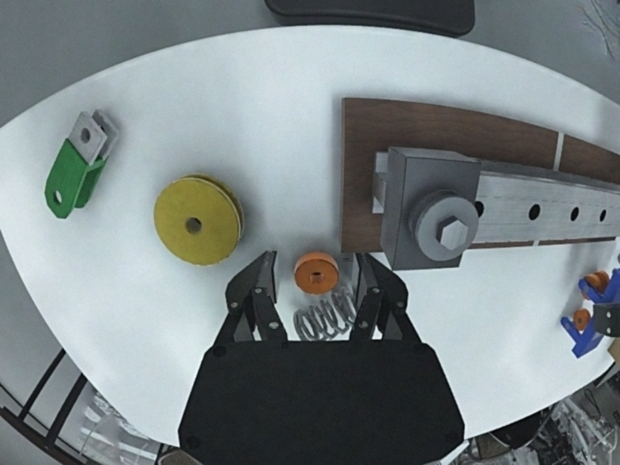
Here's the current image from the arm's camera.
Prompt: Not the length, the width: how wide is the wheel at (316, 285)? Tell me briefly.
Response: I'd say 27 millimetres.

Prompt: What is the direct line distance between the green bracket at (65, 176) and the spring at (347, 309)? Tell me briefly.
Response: It's about 201 millimetres.

